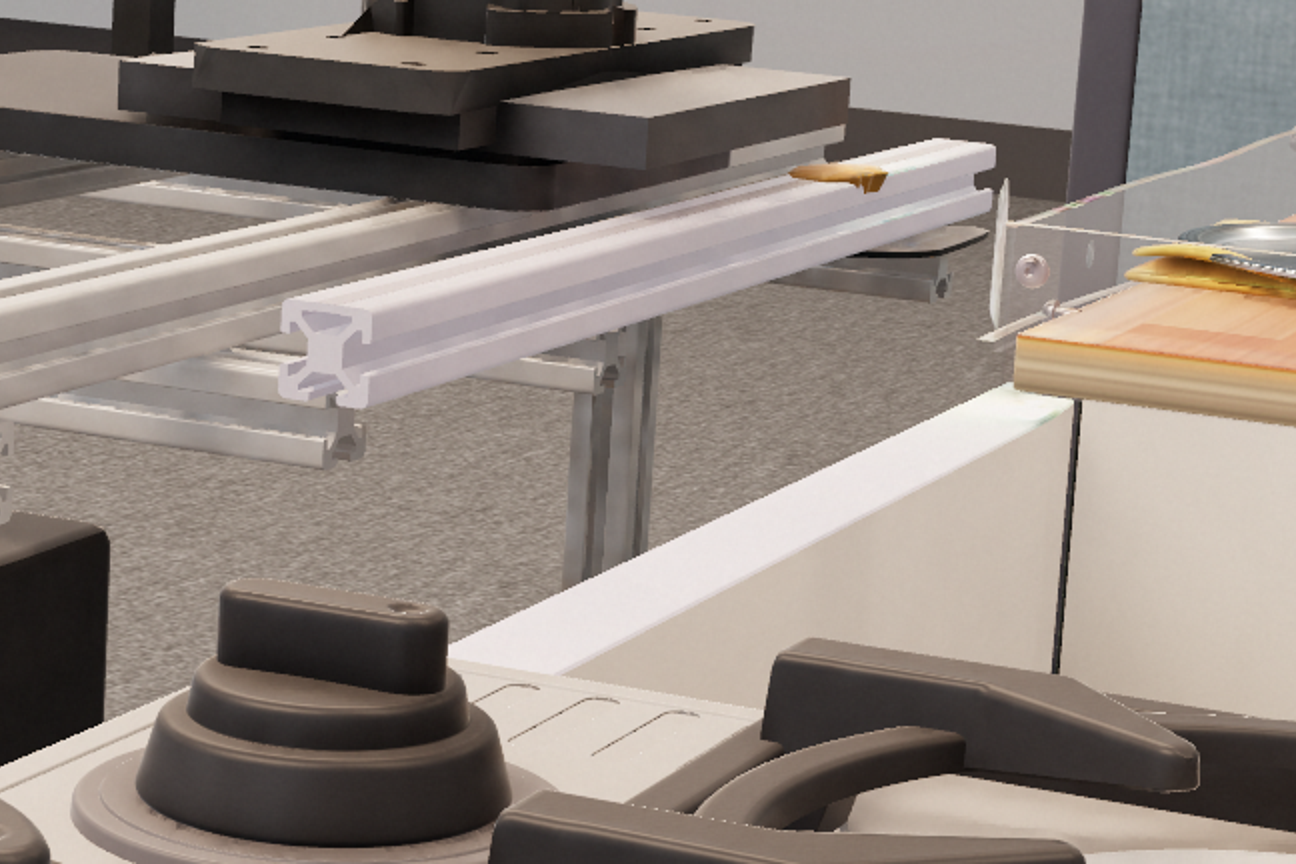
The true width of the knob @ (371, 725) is 3.3 centimeters.
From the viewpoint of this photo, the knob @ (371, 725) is 35.4 centimeters away.
